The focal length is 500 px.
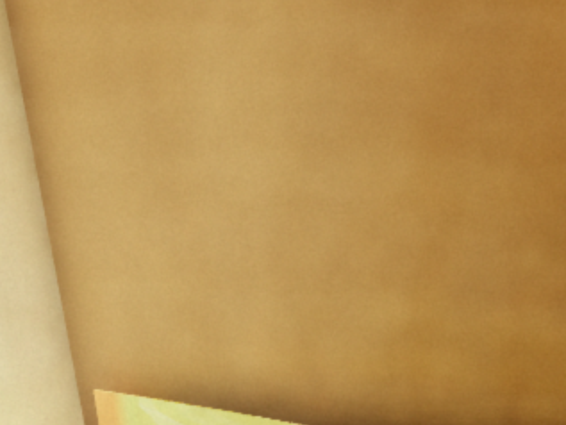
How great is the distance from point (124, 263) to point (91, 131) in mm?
25

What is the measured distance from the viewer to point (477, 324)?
0.265 ft

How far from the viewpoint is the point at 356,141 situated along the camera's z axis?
0.286 feet

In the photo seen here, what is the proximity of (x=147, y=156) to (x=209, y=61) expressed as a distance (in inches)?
0.83

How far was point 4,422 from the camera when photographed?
106 millimetres

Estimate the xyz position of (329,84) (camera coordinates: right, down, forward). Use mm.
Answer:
(9, -20, 88)

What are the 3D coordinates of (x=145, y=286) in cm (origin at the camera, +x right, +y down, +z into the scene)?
(-2.5, 1.6, 10.9)

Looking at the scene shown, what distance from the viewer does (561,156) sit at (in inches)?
2.85

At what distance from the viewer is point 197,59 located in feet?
0.32

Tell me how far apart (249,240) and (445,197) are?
0.04 meters

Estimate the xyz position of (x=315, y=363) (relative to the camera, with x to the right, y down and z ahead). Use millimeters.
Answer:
(7, 29, 95)

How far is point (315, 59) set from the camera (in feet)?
0.29

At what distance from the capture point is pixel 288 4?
3.54 inches

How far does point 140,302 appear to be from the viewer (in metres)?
0.11

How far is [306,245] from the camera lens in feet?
0.31
